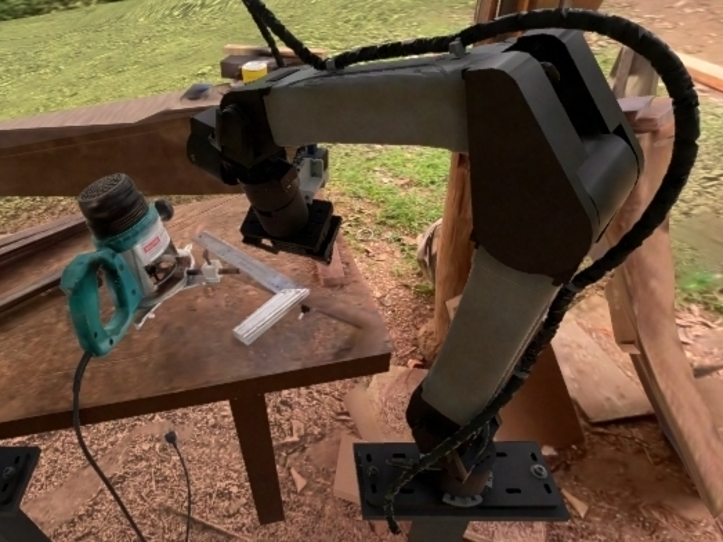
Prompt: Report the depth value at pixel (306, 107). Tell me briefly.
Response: Somewhere near 0.369 m.

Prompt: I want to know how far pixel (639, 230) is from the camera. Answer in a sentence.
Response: It's about 0.324 m away.

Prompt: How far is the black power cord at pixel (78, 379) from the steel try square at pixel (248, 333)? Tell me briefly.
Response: Straight line: 0.256 m.

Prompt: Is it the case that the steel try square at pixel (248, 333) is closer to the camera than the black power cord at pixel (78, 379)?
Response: No.

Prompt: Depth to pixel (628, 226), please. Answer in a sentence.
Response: Its depth is about 1.066 m.

